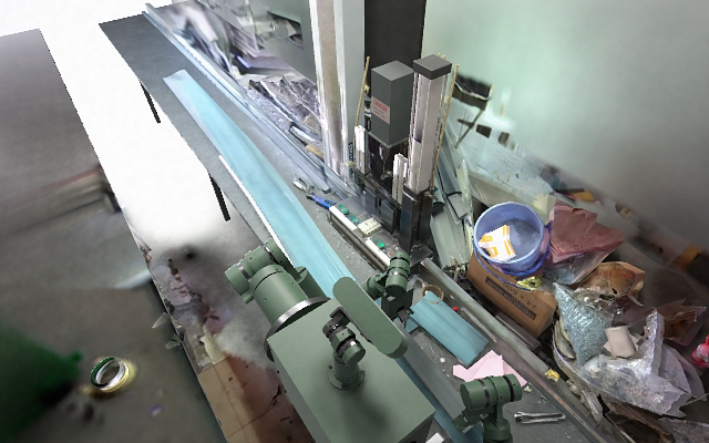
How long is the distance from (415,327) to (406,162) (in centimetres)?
57.2

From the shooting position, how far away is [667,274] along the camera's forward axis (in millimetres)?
1243

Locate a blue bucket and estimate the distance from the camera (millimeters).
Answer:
[535,235], 1318 millimeters

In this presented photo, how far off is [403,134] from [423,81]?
332 mm

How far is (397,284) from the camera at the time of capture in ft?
3.361

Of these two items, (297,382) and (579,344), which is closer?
(297,382)

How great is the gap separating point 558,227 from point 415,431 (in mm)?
847

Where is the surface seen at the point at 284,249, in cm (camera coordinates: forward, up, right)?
(164.9, -11.5, -28.7)

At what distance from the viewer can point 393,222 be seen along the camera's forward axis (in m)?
1.575

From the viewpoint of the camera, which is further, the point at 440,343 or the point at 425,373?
the point at 440,343

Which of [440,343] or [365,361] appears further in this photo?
[440,343]

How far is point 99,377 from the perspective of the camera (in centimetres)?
123.3

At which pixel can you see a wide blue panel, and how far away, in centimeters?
(308, 255), 160.7 centimeters

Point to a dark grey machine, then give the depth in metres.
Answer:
(397, 119), 1.319 metres

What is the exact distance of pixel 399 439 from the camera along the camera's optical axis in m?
0.665

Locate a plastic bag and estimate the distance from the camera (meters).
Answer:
(579, 267), 1.158 meters

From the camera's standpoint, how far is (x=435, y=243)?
5.008ft

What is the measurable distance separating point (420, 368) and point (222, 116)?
1791mm

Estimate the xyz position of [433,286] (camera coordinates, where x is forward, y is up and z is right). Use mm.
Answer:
(1504, -241, 295)

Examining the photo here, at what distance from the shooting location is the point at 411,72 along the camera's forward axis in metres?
1.239

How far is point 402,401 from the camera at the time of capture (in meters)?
0.707
